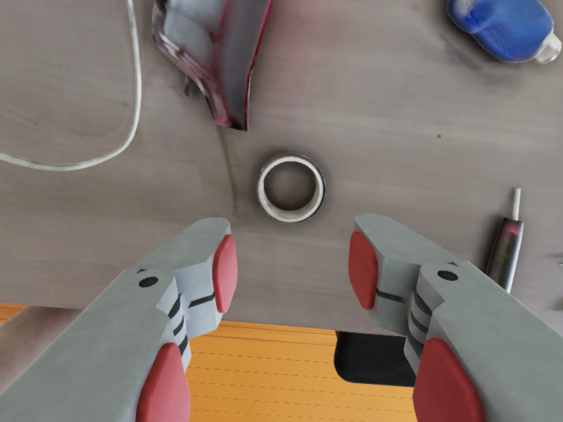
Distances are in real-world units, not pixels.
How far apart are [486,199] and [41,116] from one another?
32.4 centimetres

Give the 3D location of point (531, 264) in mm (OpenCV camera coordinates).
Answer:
(204, 43, 213)

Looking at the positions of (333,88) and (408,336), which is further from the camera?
(333,88)

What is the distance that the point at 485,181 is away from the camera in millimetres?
193

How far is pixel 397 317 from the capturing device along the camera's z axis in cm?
10.5

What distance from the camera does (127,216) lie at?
20.0 cm

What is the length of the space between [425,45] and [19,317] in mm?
424

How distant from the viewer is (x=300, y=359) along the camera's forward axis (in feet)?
3.829

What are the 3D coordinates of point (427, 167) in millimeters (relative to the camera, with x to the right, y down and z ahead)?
(106, -31, 190)

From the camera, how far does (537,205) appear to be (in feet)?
0.650

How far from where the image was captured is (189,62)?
0.159 meters

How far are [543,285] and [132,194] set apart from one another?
34.0 cm

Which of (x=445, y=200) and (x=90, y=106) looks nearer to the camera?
(x=90, y=106)

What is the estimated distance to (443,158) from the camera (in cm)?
18.8

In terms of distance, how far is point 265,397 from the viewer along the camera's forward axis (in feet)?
4.048

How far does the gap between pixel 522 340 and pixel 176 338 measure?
0.098 metres

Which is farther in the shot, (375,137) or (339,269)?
(339,269)
